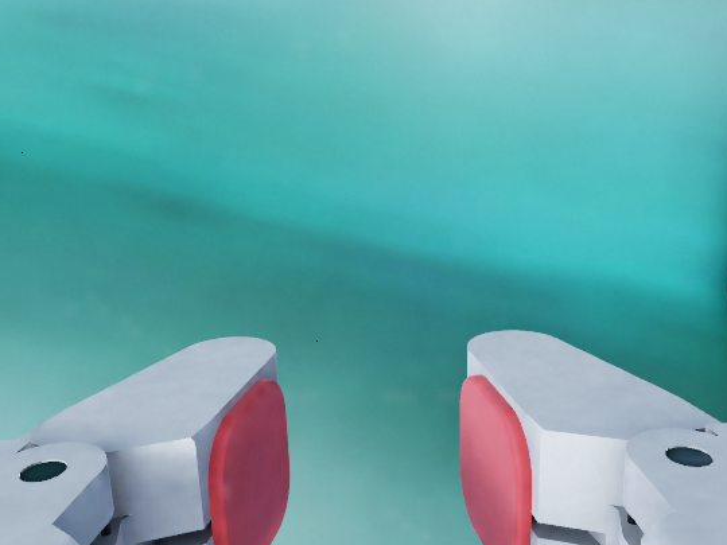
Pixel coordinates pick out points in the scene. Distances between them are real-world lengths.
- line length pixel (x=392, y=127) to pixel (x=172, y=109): 7.5 cm
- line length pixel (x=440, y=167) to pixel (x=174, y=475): 15.8 cm
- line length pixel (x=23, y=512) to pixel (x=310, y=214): 16.3 cm
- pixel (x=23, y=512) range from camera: 9.0 cm
